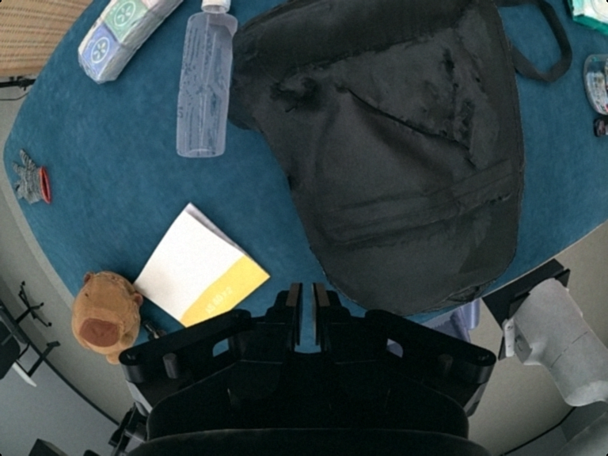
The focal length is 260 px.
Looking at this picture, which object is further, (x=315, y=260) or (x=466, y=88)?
(x=315, y=260)

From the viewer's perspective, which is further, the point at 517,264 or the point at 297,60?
the point at 517,264

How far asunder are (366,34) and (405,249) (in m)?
0.233

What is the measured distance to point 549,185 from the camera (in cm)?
27.2

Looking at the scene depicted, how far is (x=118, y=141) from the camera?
292 millimetres

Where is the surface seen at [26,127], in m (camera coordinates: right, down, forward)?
(-0.555, -0.202, 0.277)

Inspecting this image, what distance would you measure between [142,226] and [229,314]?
327mm

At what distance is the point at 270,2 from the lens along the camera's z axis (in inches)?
8.45

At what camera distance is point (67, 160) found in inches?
12.06

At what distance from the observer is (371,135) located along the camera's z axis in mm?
220

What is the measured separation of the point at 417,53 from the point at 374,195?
153mm

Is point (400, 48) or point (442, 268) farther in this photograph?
point (442, 268)

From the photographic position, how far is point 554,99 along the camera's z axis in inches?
8.53

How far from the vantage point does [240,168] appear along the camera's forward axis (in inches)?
11.91

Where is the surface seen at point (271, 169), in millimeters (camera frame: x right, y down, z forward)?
(-39, -69, 301)

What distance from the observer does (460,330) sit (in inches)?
19.78

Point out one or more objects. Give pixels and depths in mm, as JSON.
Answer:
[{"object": "brown capybara plush", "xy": [108, 293], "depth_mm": 315}, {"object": "clear plastic bottle", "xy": [207, 119], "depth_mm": 232}, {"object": "grey glove", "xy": [33, 181], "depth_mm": 316}, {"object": "black bag", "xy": [359, 152], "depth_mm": 226}]

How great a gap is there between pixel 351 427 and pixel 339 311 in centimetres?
6.2
